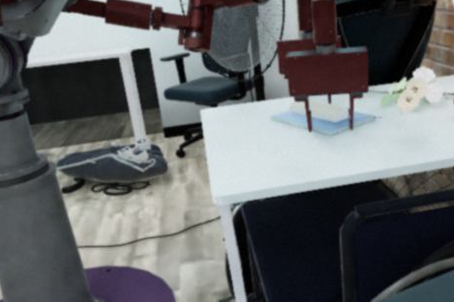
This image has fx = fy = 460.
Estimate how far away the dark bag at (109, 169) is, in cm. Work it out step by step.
Actual size ~ 59.5 cm
Opposite edges: (73, 177), (165, 159)
Size in pixels = sqrt((165 - 73)**2 + (177 - 159)**2) = 94 px
Depth = focal length * actual size / size in pixels = 460 * 59.5 / 94 = 291.2 cm
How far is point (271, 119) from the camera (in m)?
1.143
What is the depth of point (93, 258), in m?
1.994
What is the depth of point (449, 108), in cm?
109.5
